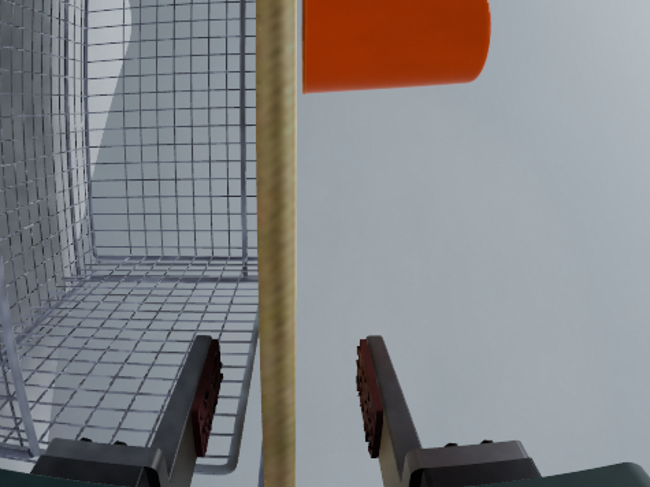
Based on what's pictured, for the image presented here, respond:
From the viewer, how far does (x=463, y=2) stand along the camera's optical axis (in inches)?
8.28

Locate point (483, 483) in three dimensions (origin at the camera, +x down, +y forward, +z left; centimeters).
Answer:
(4.6, 9.1, -3.1)

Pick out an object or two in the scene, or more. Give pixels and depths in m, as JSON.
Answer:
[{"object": "orange cup", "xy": [377, 32], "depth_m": 0.209}]

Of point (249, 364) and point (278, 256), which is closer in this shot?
point (278, 256)

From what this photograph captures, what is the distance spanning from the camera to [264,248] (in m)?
0.13

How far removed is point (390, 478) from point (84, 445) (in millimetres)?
70

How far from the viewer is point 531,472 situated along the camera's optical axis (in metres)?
0.09

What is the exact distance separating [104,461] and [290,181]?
0.07 metres

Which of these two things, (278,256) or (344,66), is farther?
(344,66)

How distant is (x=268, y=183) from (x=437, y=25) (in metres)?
0.13

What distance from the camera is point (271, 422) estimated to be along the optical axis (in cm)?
14.0

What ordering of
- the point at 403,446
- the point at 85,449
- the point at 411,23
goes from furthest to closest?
the point at 411,23, the point at 403,446, the point at 85,449

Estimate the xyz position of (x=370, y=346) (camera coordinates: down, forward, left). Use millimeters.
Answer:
(32, 162, -14)

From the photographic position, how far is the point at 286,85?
118mm

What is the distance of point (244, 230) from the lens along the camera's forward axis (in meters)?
0.39

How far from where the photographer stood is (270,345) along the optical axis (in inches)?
5.26

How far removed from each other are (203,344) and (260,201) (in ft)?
0.20

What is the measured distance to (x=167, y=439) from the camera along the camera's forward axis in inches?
4.55
